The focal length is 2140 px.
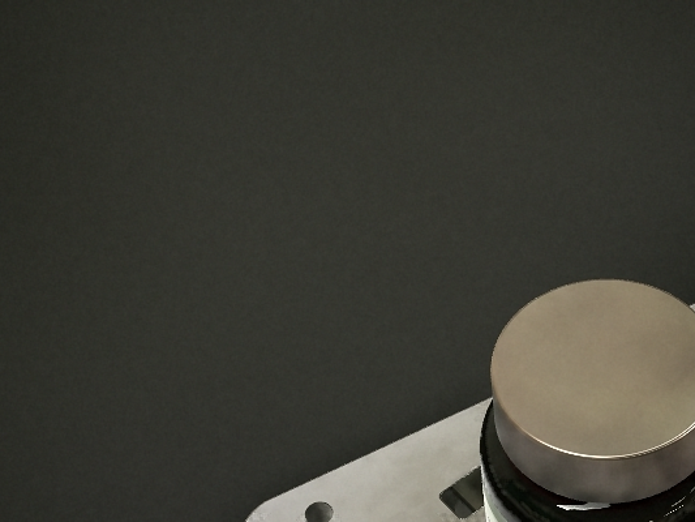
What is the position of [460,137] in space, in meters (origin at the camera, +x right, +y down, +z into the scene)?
(0.040, -0.043, 0.754)

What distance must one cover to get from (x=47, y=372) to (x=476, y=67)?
0.637 ft

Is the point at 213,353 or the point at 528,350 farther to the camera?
the point at 213,353

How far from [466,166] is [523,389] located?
0.806 ft

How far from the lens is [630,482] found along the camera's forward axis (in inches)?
19.62

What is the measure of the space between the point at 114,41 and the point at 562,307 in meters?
0.331

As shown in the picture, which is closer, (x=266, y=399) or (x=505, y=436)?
(x=505, y=436)

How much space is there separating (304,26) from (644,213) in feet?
0.517

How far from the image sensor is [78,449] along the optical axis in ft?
2.236

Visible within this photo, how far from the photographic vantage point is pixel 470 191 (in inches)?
28.99

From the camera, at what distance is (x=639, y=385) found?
0.504 meters

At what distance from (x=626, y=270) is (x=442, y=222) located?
66mm

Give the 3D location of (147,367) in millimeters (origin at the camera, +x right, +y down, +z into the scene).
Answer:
(-65, 35, 700)

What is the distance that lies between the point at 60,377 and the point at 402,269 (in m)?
0.118

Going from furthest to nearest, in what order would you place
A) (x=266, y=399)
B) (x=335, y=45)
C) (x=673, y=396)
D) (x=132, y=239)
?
(x=335, y=45)
(x=132, y=239)
(x=266, y=399)
(x=673, y=396)

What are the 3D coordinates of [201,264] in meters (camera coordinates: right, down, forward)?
(-0.050, 0.001, 0.728)

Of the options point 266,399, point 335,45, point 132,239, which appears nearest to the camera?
point 266,399

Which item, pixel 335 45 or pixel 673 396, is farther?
pixel 335 45

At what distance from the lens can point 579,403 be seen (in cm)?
50.2

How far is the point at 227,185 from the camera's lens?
750mm

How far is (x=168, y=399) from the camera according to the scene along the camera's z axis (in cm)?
69.1

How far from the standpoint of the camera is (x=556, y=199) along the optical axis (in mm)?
730

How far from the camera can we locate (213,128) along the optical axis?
770 mm
